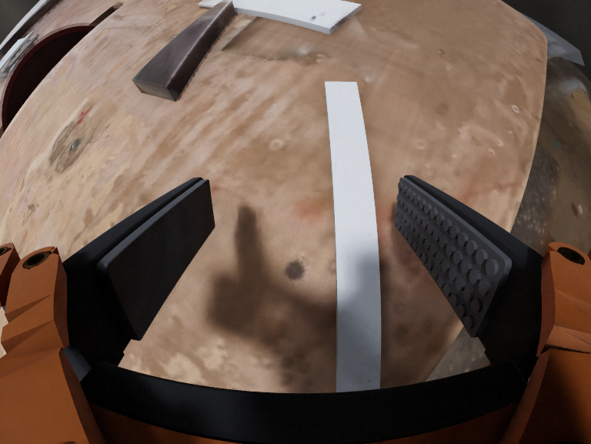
Give me the direct distance from the dark wedge near (185, 57) to the narrow white offcut strip near (356, 174).
A. 0.151 m
B. 0.310 m
C. 0.636 m
D. 0.073 m
A
Estimate how far from the lens the spot at (153, 77) is.
A. 0.272 m
B. 0.153 m
C. 0.049 m
D. 0.086 m
B
Given the dark wedge near (185, 57) and the narrow white offcut strip near (356, 174), return the one closer to the camera.
A. the narrow white offcut strip
B. the dark wedge
A
Need depth of the spot at (355, 122) from the camera.
A. 0.095 m
B. 0.144 m
B
